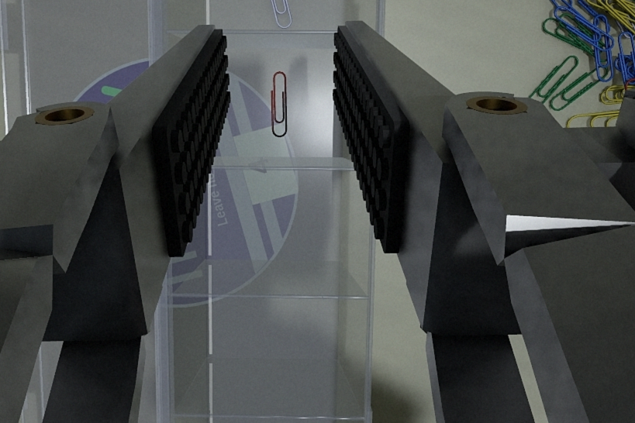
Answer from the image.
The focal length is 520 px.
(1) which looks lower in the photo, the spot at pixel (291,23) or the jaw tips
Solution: the jaw tips
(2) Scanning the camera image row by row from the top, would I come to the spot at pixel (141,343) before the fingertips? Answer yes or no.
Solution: no
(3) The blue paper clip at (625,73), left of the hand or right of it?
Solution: right
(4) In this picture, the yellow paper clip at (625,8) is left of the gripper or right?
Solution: right
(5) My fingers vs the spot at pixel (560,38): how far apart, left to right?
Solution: 13.5 cm right
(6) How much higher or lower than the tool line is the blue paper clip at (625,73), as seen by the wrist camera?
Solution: 3.0 cm down
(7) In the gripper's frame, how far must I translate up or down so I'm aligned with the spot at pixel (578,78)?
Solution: 3.4 cm down
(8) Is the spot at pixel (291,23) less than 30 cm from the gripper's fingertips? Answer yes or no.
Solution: yes
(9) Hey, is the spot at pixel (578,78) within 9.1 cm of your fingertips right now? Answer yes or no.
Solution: no
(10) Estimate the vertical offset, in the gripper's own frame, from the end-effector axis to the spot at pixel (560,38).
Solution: 1.6 cm down
